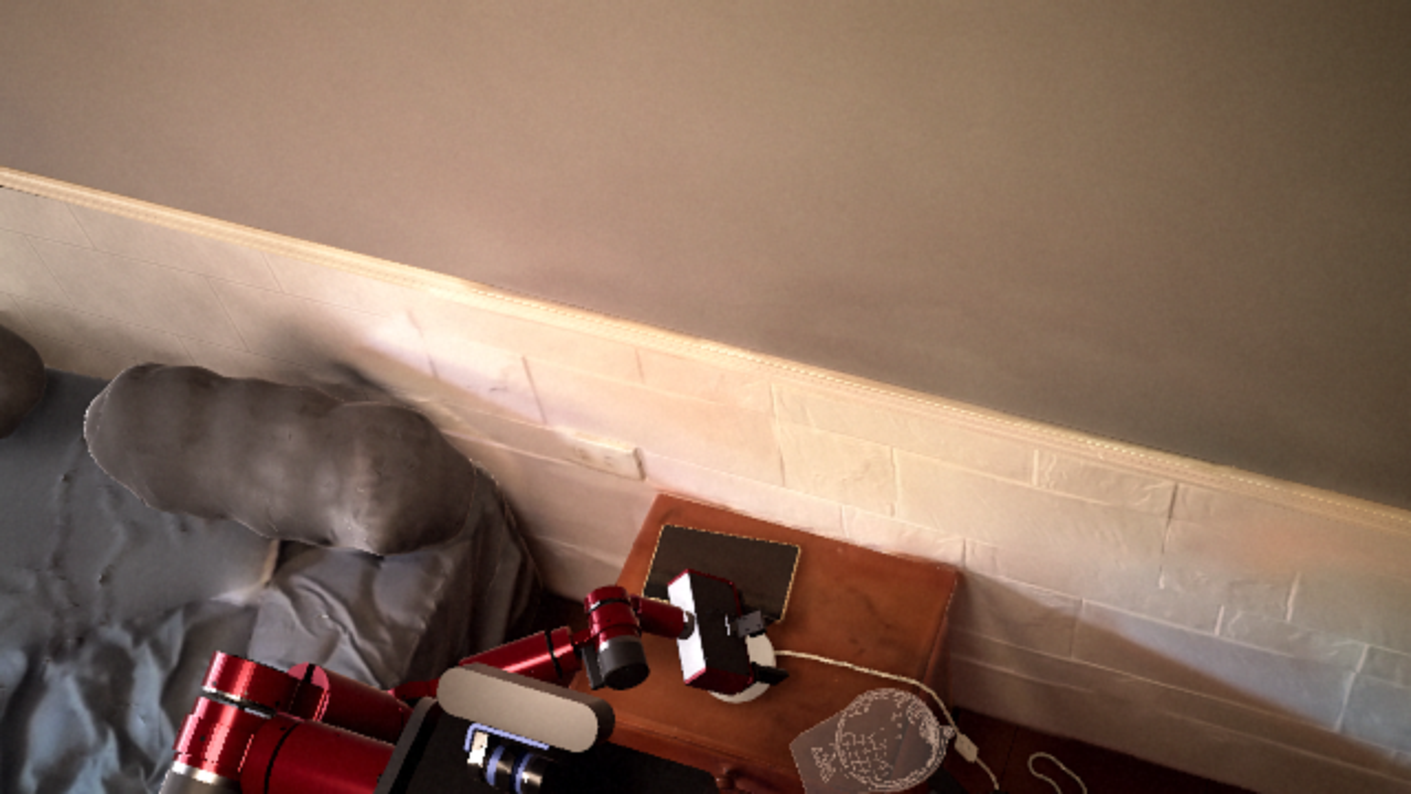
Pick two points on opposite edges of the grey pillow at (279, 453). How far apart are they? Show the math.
True size: about 22.3 cm
Opposite edges: (265, 535), (292, 384)
Size in the image = sqrt((292 - 265)^2 + (535 - 384)^2) = 153 px
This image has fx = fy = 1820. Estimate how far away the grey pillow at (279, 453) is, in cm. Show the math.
Distance = focal length * true size / size in the image = 1820 * 22.3 / 153 = 265.3 cm
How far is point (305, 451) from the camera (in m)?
2.55
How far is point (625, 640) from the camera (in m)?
2.19
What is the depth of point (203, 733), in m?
1.90
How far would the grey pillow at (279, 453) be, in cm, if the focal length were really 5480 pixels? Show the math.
Distance = focal length * true size / size in the image = 5480 * 22.3 / 153 = 798.7 cm
